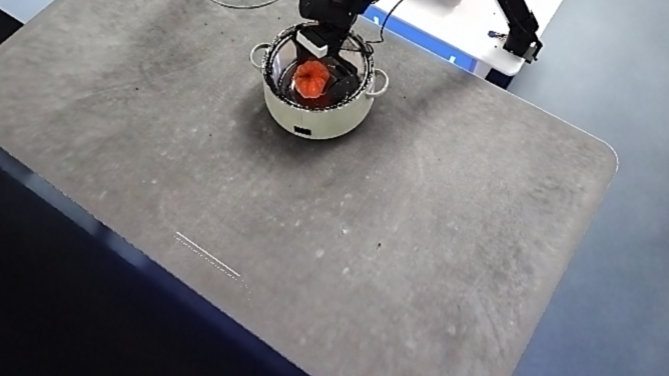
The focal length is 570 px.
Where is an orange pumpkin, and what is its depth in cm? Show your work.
Position in the image: (312, 71)
Edge pixels: (311, 61), (311, 98)
Size in the image = 98 - 61 = 37 px
True size ~ 8.0 cm
Distance = focal length * true size / size in the image = 570 * 8.0 / 37 = 123.2 cm
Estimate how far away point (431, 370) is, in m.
1.05
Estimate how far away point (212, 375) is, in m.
1.74
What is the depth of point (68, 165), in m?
1.23
